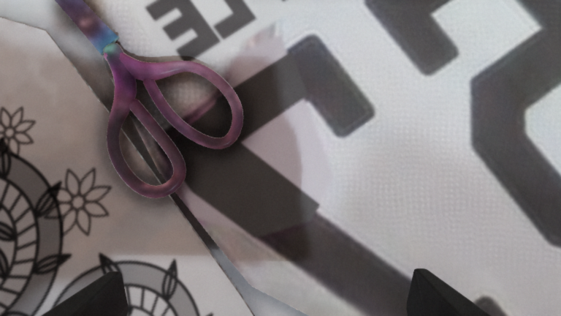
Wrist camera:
In this picture, how far from the camera is the spot at (318,281) in centimeters? Answer in a sentence.
Its depth is about 17.5 cm.
What's the depth to the purple scissors seen at (123,86) in centimeters? Tell me briefly.
Estimated at 17.8 cm.
how far the purple scissors seen at (123,86) from the spot at (109,46)
[centimeters] Tell me briefly.
About 1.9 cm apart.
Please tell me the depth of the spot at (237,298) as seen from the camera. [centimeters] Tell me briefly.
About 17.8 cm.
